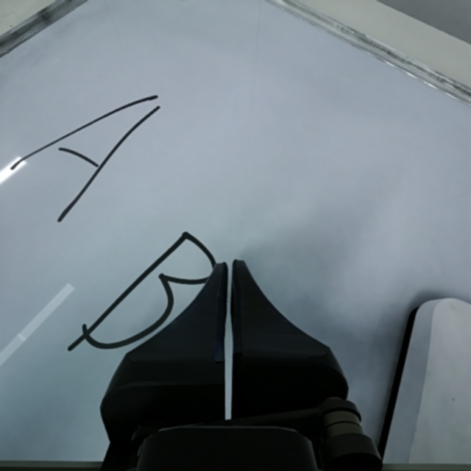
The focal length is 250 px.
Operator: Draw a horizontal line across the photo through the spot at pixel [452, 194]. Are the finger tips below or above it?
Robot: The finger tips appear below the spot at pixel [452, 194] in the photo.
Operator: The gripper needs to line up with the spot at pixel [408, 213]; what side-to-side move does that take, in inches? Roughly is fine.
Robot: Maybe 5 in to the right.
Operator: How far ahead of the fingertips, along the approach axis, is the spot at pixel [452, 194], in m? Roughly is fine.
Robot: 0.07 m forward.
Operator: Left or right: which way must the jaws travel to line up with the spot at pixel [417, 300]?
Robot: Right!
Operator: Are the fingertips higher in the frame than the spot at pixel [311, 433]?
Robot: Yes.
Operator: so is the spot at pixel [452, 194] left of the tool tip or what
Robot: No.
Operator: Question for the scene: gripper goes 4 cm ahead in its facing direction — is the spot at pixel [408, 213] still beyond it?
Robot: Yes.
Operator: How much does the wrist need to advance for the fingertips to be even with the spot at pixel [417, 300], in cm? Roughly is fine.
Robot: 2 cm in the pointing direction.
